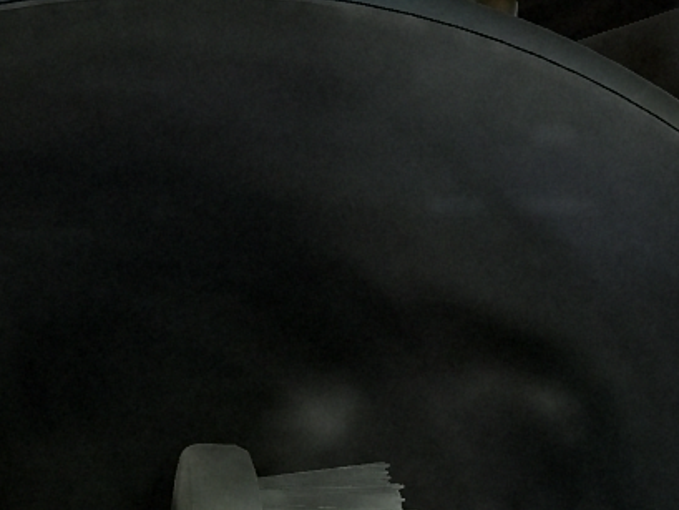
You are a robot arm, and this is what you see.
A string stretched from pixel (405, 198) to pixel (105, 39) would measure 5.6 cm.
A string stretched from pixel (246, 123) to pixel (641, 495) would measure 7.5 cm.
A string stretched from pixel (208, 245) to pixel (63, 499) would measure 4.0 cm.
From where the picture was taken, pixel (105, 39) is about 9.7 cm away.
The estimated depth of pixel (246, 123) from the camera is 13.2 cm.
